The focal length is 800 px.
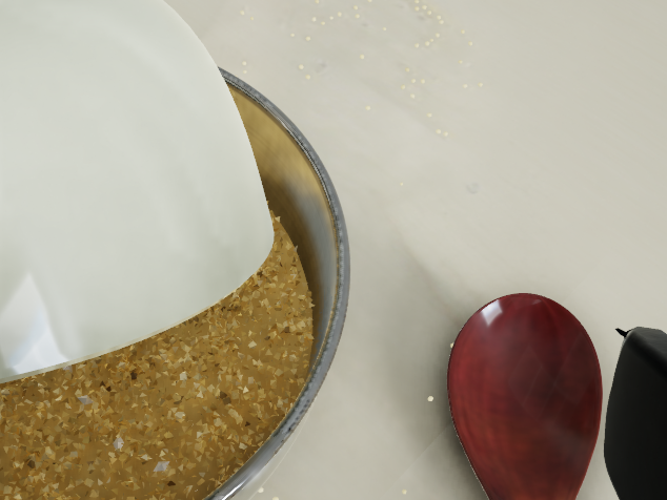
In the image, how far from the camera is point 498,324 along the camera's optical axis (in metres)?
0.226

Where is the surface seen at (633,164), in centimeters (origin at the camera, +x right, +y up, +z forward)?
(10.7, 3.1, 28.6)

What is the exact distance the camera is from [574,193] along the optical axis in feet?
0.904

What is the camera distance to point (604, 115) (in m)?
0.300

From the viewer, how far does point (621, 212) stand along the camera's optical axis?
272mm

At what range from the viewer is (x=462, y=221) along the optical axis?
0.868ft

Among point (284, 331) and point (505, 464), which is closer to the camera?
point (284, 331)

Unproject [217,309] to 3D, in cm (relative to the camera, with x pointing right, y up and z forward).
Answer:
(-2.7, -1.4, 18.5)

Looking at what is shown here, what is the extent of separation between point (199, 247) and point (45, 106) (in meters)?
0.030

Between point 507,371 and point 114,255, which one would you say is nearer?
point 114,255

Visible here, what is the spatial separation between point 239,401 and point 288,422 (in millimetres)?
23

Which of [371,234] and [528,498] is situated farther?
[371,234]

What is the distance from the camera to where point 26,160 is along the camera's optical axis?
100mm

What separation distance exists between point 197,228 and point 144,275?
0.041 feet

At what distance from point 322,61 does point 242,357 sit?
0.162 metres

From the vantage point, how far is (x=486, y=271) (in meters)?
0.254

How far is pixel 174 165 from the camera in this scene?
0.380 feet
